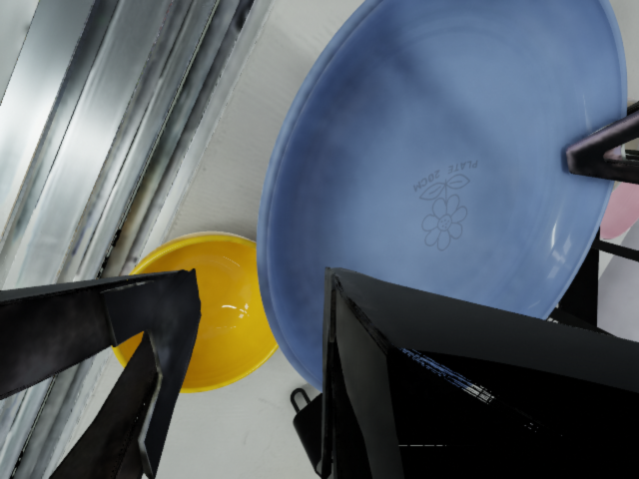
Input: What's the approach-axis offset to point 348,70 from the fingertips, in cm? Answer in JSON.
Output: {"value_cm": 5.0}
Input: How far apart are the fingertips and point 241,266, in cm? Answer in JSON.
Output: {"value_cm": 17.2}
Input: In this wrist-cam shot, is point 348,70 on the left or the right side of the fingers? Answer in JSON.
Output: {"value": "right"}
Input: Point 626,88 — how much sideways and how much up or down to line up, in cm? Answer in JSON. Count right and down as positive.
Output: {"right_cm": 15.9, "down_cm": -5.9}
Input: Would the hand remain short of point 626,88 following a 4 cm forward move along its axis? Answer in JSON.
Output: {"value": true}
